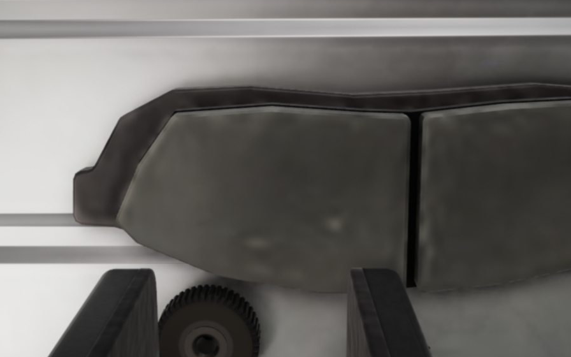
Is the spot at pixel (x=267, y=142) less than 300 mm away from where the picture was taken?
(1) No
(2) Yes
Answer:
(2)
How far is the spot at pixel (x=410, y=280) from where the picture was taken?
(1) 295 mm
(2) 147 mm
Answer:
(2)
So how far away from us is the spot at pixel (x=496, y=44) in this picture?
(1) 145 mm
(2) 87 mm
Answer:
(1)
